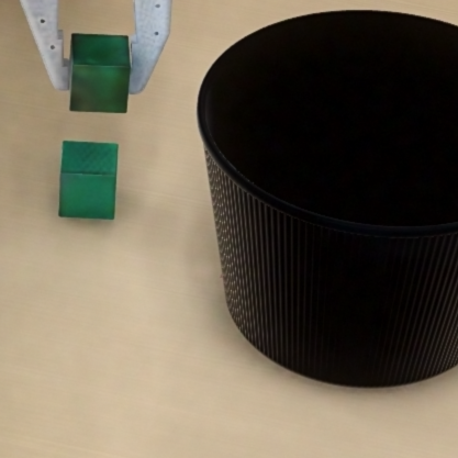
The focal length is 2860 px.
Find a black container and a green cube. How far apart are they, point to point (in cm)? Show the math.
Black container: at (335, 271), depth ≈ 93.1 cm
Green cube: at (108, 55), depth ≈ 100.3 cm
Offset in the image plane ≈ 11.2 cm
Depth offset = 100.3 - 93.1 = 7.2 cm
Total distance = √(offset in the image plane² + depth offset²) = √(11.2² + 7.2²) = 13.3 cm
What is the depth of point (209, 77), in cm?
96.9
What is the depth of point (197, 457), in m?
0.942
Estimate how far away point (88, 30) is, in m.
1.132
